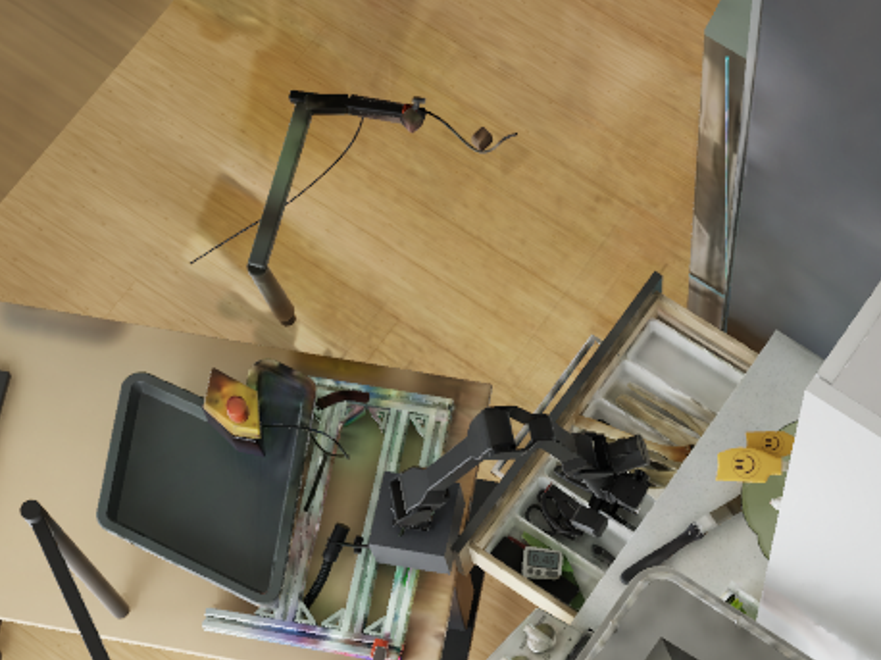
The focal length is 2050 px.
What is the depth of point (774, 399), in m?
3.75
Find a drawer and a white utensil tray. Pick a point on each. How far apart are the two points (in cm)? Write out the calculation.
Drawer: at (706, 335), depth: about 391.7 cm
White utensil tray: at (666, 368), depth: about 394.7 cm
Gap across the image: about 9.8 cm
Depth gap = 394.7 - 391.7 = 3.0 cm
Distance = sqrt(gap across the image^2 + depth gap^2) = sqrt(9.8^2 + 3.0^2) = 10.2 cm
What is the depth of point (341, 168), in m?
4.95
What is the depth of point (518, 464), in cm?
377.4
